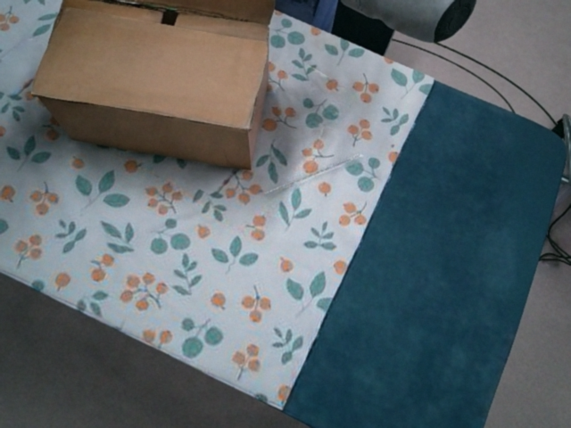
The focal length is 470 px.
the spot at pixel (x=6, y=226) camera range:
83 cm.
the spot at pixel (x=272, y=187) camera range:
86 cm.
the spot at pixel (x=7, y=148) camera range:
86 cm.
